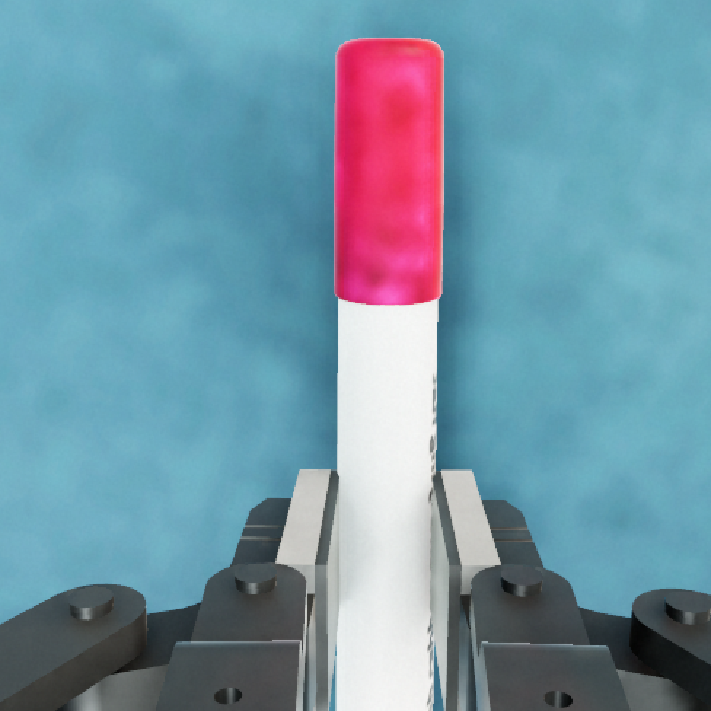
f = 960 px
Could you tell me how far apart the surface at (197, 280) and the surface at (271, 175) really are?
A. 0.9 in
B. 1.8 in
A. 0.9 in
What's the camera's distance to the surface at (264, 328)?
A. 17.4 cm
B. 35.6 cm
A. 17.4 cm
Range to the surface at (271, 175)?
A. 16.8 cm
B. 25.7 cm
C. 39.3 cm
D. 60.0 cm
A. 16.8 cm
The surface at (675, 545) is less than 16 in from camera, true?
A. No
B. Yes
B. Yes
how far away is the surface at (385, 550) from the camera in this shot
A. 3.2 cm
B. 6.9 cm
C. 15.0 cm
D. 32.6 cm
C. 15.0 cm
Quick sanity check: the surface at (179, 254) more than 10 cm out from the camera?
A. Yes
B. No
A. Yes
